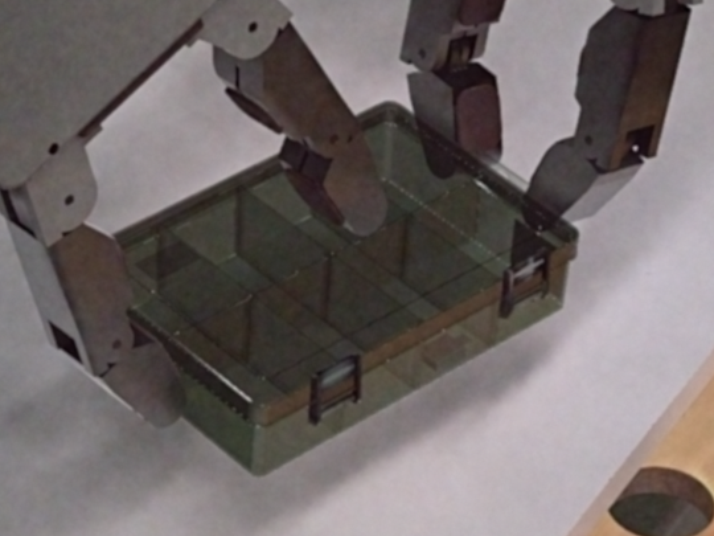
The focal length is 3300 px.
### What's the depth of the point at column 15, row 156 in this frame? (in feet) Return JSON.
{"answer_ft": 4.3}

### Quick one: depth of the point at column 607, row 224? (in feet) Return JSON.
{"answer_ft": 5.4}

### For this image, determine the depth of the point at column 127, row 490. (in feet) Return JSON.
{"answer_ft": 4.9}

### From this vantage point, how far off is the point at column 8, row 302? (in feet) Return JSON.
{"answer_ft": 5.2}

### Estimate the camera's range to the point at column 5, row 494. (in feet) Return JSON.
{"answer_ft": 4.9}

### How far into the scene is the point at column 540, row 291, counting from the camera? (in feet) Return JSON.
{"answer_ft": 4.9}

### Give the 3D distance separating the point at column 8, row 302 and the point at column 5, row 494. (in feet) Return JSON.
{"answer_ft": 0.4}

